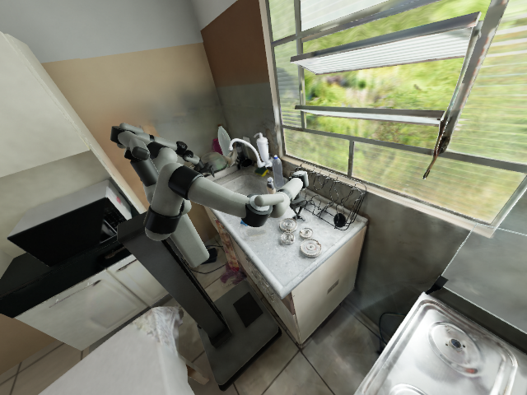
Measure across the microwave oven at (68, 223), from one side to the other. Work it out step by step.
Real size ≈ 39.5 cm
Edges: (56, 199), (82, 251)
Apparent size = sqrt((82 - 56)^2 + (251 - 199)^2) = 58 px
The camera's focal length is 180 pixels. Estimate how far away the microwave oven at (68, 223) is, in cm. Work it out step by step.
Distance from the camera = focal length * real size / apparent size = 180 * 39.5 / 58 = 122.6 cm
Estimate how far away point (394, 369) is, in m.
0.543
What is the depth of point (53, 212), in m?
1.081
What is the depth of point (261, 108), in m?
1.181
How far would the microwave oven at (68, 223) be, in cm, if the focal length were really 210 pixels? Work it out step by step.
Distance from the camera = focal length * real size / apparent size = 210 * 39.5 / 58 = 143.0 cm
